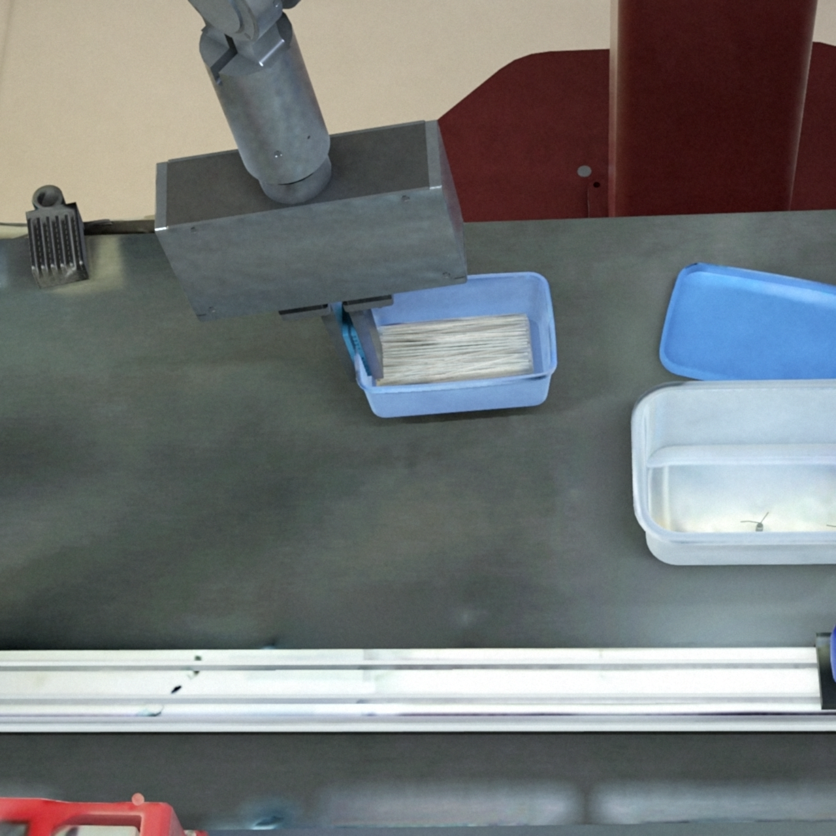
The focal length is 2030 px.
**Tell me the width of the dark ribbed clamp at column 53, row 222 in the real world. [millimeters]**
34

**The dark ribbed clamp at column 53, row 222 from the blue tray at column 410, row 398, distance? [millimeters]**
282

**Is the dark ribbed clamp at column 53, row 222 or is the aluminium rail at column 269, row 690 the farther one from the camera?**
dark ribbed clamp

